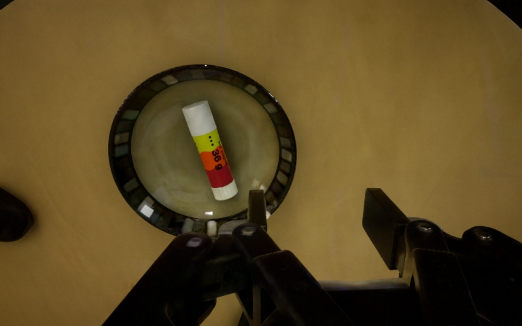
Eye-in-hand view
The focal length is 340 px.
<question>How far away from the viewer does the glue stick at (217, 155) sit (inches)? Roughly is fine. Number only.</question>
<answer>15</answer>
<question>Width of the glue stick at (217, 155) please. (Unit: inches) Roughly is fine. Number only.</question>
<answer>1</answer>
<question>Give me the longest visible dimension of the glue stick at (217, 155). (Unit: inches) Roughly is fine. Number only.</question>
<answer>3</answer>
